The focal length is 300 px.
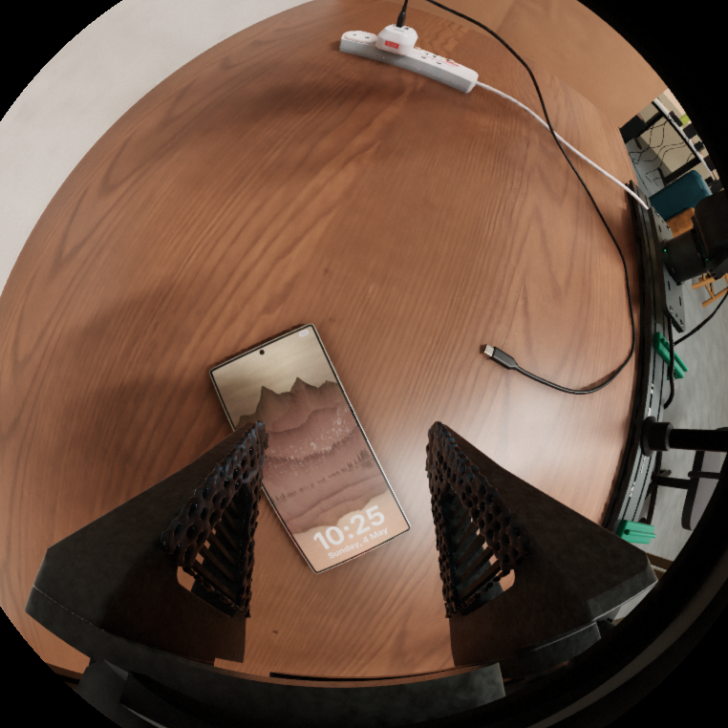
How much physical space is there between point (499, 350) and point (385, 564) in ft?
0.62

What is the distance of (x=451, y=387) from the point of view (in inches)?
8.62

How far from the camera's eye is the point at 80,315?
0.18 meters

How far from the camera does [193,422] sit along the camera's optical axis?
185 mm

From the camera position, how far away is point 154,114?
210 millimetres

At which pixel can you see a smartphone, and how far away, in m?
(328, 466), 0.187 m

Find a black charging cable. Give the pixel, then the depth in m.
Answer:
(529, 375), 0.228 m

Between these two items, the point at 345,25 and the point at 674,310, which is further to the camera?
the point at 345,25

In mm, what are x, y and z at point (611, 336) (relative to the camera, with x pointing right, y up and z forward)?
(283, 31, 261)

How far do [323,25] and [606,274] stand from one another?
1.995 feet

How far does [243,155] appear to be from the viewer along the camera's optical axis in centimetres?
21.8

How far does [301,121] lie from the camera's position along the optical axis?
23.4 centimetres

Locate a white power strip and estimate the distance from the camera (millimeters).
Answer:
[450, 73], 260 millimeters

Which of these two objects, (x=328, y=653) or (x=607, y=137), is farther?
(x=607, y=137)

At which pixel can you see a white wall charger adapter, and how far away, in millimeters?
(398, 41), 225 millimeters

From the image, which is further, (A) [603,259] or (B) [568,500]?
(A) [603,259]

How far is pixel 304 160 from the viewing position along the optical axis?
0.743 ft

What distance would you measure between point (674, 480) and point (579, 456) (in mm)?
1673

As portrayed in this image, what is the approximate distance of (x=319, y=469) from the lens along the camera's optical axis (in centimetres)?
18.6

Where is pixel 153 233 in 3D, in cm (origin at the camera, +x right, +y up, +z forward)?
(-18.0, 11.2, 19.6)

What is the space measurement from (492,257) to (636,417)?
0.856 ft
